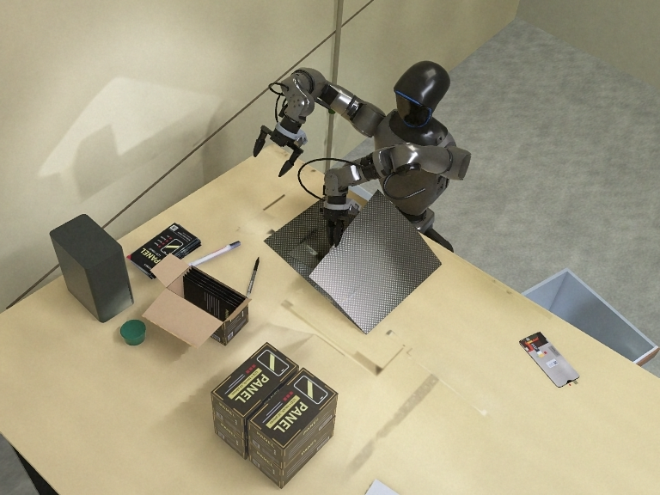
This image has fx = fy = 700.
Question: The black packet near (x=180, y=238) closer than 1m to the lens? True or false?
Answer: False

Question: The open carton box near (x=178, y=320) closer than 1m to the lens? True or false?
Answer: False

Question: The point at (x=257, y=363) closer than 0.7m to the lens? True or false?
Answer: False

Question: The green lid near (x=136, y=333) closer than 2.5m to the lens? True or false?
Answer: True

Question: The point at (x=319, y=223) closer than 4.6m to the lens? True or false?
Answer: True

Question: The mat near (x=365, y=273) closer than 0.9m to the lens? True or false?
Answer: False

